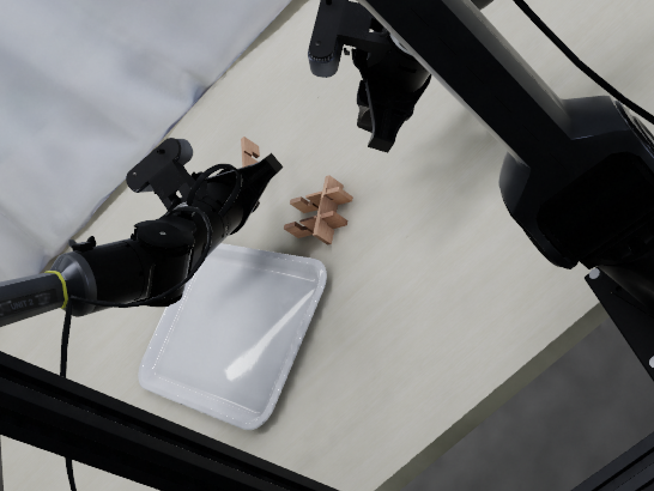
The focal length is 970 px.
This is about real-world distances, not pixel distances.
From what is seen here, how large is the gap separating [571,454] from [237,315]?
2.486 feet

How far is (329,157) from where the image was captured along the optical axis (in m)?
1.123

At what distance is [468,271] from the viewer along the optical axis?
901 millimetres

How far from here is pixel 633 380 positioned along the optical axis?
158.4 centimetres

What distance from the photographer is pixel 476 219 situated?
924 millimetres

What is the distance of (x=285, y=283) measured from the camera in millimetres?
1071

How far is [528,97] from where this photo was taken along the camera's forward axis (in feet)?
1.856

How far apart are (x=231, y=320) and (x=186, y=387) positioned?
0.094m

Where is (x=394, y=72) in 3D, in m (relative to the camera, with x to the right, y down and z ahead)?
(0.060, -0.153, 0.859)

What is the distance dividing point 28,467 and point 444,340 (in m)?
0.665

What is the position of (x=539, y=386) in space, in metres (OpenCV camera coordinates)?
(0.373, 0.247, 1.700)

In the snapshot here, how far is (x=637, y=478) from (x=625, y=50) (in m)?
0.396

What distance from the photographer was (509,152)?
601 mm

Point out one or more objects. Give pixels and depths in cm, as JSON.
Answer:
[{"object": "white tray", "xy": [230, 346], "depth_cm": 108.6}]

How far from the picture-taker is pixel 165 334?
3.878 ft
